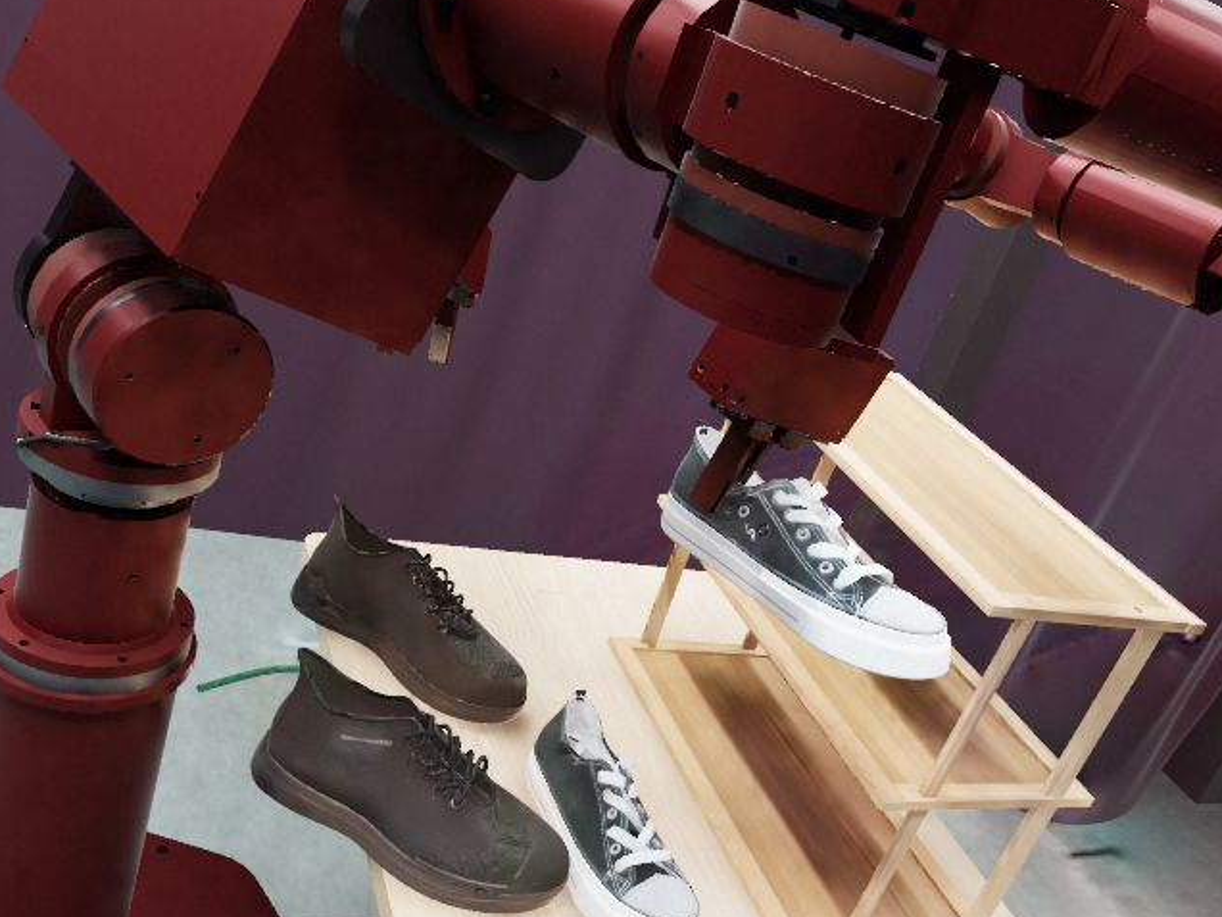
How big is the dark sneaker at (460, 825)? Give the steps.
Actual span ≈ 26.7 cm
Opposite edges: (278, 708), (560, 890)
Span in the image = √((560 - 278)² + (890 - 708)²) = 336 px
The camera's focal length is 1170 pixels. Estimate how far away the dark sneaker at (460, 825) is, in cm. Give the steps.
Distance = focal length × actual span / span in the image = 1170 × 26.7 / 336 = 93.0 cm
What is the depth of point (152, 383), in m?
0.69
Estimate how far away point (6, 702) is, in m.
0.79
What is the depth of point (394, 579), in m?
1.12
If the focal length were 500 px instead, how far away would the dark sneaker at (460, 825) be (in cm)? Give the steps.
Distance = focal length × actual span / span in the image = 500 × 26.7 / 336 = 39.7 cm
